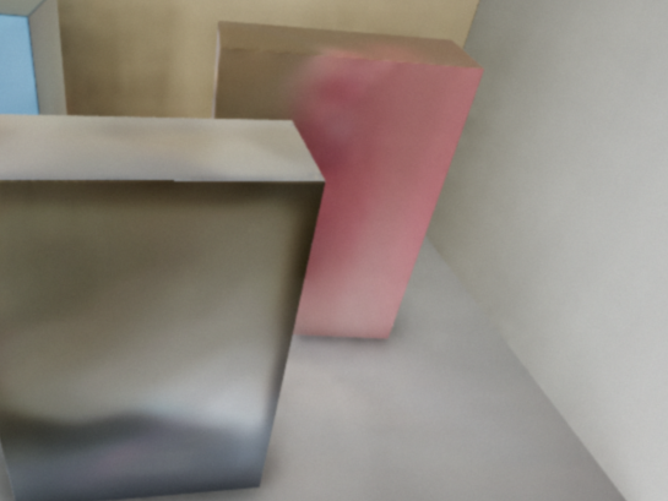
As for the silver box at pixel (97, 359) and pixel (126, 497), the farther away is pixel (126, 497).
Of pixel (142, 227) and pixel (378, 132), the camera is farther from pixel (378, 132).
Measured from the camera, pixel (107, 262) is twelve centimetres away.
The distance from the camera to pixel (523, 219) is twenty-eight centimetres.
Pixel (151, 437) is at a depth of seventeen centimetres.
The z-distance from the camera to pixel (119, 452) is seventeen centimetres.
